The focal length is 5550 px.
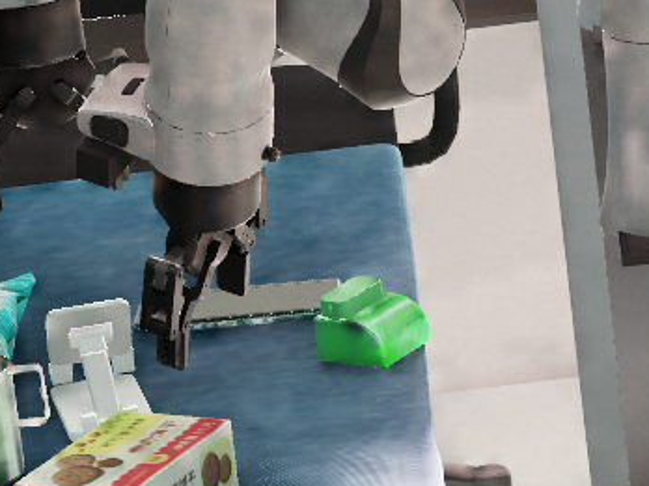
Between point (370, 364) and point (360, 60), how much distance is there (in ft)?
1.901

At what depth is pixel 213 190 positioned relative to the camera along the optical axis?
376.8 cm

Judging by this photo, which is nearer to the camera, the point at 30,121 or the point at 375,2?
the point at 375,2

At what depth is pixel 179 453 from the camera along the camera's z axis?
3.953 meters

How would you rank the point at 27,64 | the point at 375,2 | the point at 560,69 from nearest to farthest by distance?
the point at 375,2 < the point at 27,64 < the point at 560,69

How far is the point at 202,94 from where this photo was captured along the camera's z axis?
146.09 inches

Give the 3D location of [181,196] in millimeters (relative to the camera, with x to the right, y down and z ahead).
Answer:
(-97, -32, 3776)

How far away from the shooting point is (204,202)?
3774mm

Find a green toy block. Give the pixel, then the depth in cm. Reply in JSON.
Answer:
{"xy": [360, 308], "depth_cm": 425.3}

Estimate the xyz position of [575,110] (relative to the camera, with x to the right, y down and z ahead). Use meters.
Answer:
(0.261, -0.138, 5.766)

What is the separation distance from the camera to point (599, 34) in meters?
4.275

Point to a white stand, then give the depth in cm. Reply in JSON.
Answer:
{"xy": [109, 319], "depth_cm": 420.0}

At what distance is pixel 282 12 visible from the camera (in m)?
3.733

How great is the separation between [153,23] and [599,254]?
2.162 m

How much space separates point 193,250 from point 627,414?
671 millimetres

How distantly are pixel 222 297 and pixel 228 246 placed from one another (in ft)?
1.797

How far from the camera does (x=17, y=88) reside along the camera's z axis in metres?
4.127

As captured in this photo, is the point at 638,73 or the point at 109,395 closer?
the point at 638,73

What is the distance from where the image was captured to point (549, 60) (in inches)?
226.32
